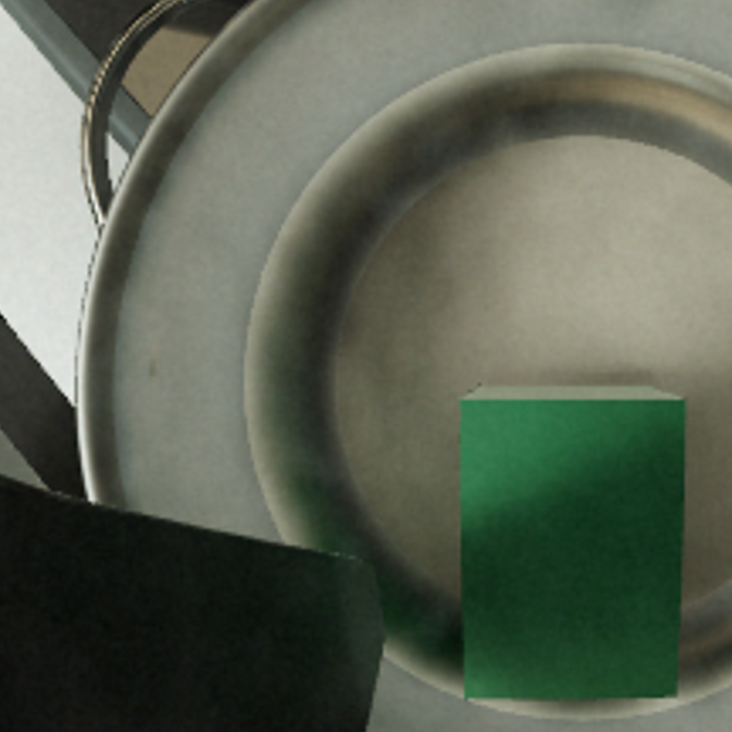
Operator: distance from the green block located at (526,499) to the point at (86,438)?
A) 36 mm
B) 52 mm
Robot: B
Operator: So how far away from us is the green block located at (526,499) in this picture?
A) 303 mm
B) 538 mm
C) 96 mm
D) 171 mm
Robot: C
Operator: Give me the range from the camera to the point at (611,628).
A) 191 mm
B) 779 mm
C) 94 mm
D) 385 mm
Robot: C
Operator: The point at (713,45) or the point at (421,110), which one's closer?
A) the point at (421,110)
B) the point at (713,45)
Robot: B
Operator: What's the distance from my viewpoint to the point at (652,479)?
A) 93 mm
B) 54 mm
C) 160 mm
Robot: A
